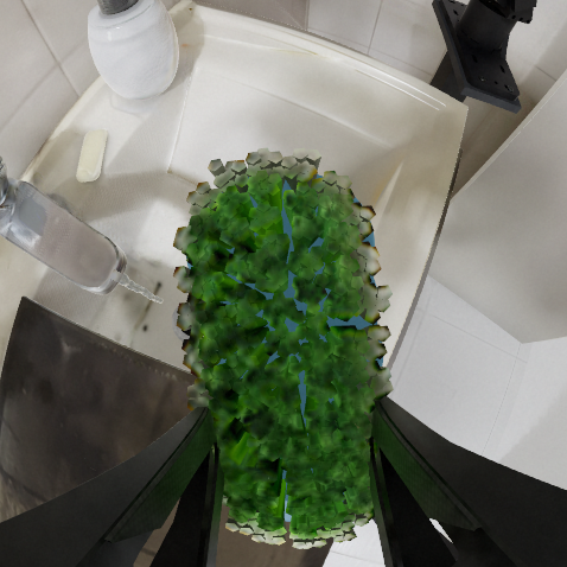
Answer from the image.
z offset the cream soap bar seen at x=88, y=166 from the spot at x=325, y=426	14.9 cm
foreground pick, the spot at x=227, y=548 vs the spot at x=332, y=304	the spot at x=332, y=304
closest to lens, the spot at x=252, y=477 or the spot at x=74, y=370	the spot at x=252, y=477
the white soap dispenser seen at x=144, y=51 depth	19.0 cm
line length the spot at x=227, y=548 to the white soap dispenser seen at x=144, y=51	36.1 cm
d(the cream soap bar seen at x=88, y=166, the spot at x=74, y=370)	16.2 cm
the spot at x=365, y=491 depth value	8.1 cm
